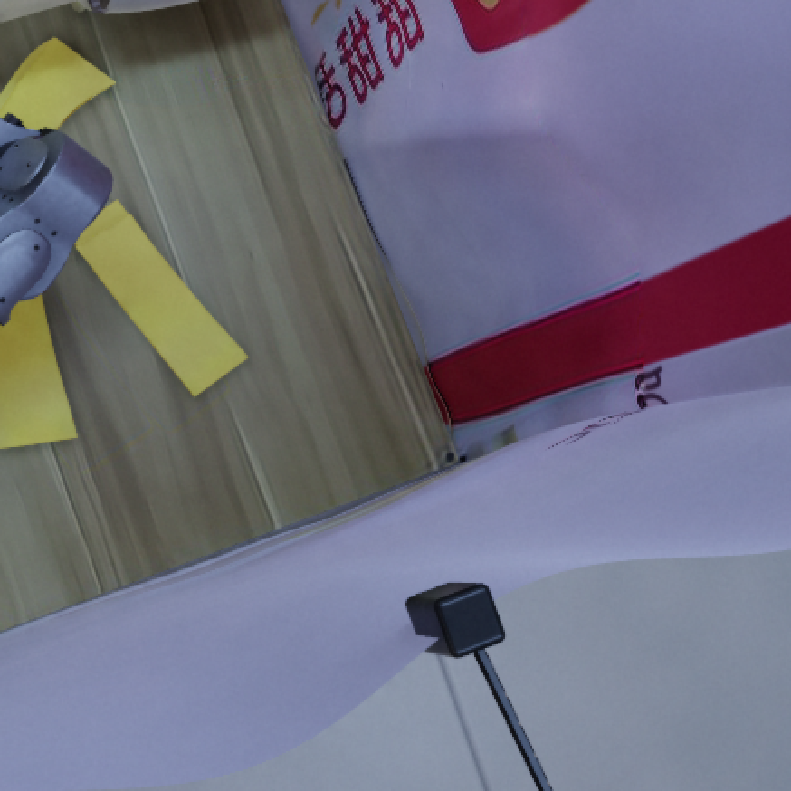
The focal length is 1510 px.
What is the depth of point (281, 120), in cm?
123.4
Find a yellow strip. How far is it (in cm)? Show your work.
Location: (203, 350)
Endpoints: (131, 318), (180, 279)
Size in the image = √((180 - 131)² + (318 - 279)²) = 63 px
Real size ≈ 5.0 cm
Distance = focal length × real size / size in the image = 1510 × 5.0 / 63 = 119.8 cm
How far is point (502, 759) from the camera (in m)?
1.869
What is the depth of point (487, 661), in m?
0.346
